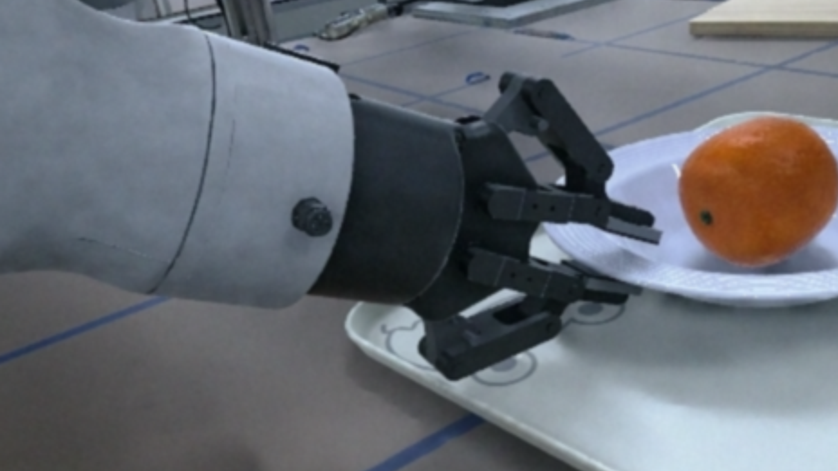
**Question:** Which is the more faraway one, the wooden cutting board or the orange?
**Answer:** The wooden cutting board.

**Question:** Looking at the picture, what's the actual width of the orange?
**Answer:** 7.6 cm.

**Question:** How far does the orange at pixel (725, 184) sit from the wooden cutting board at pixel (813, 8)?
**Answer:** 62.1 cm.

